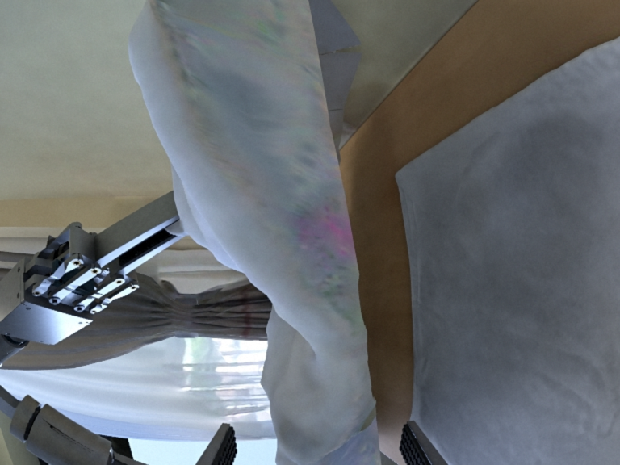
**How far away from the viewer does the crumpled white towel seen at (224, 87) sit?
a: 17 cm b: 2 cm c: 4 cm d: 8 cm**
d

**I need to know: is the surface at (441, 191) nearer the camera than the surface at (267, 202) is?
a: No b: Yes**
a

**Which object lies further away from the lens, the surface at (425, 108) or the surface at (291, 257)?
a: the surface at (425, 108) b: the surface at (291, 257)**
a

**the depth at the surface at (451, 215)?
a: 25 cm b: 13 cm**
a

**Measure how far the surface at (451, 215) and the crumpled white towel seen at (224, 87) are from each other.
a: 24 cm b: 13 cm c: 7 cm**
a

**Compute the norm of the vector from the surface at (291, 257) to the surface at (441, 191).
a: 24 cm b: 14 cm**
a

